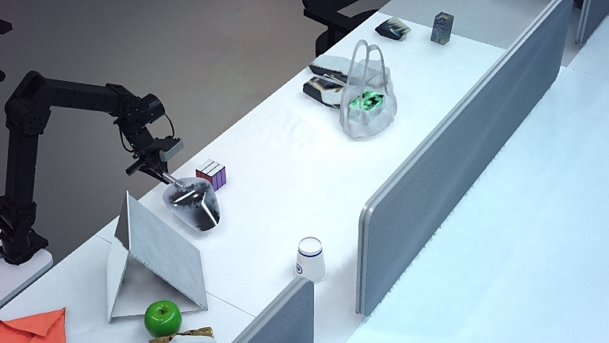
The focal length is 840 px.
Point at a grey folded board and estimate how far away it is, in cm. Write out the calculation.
Location: (179, 273)
Edges: (107, 258), (194, 246)
Span in the image = sqrt((194 - 107)^2 + (258 - 246)^2) = 88 px
True span: about 20.2 cm
Distance = focal length * true span / span in the image = 840 * 20.2 / 88 = 192.8 cm
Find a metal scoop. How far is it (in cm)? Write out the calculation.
Location: (200, 212)
Edges: (162, 197), (218, 208)
Span in the image = sqrt((218 - 162)^2 + (208 - 197)^2) = 57 px
True span: about 14.2 cm
Distance = focal length * true span / span in the image = 840 * 14.2 / 57 = 209.3 cm
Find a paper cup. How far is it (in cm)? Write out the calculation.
Location: (312, 250)
Edges: (296, 257), (324, 262)
Span in the image = sqrt((324 - 296)^2 + (262 - 257)^2) = 28 px
True span: about 6.5 cm
Distance = focal length * true span / span in the image = 840 * 6.5 / 28 = 195.0 cm
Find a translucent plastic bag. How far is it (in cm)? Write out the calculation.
Location: (363, 75)
Edges: (368, 46), (368, 136)
Span in the image = 136 - 46 = 90 px
True span: about 24.9 cm
Distance = focal length * true span / span in the image = 840 * 24.9 / 90 = 232.4 cm
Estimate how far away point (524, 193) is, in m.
2.188
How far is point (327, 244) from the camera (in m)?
2.043
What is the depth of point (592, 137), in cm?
237.8
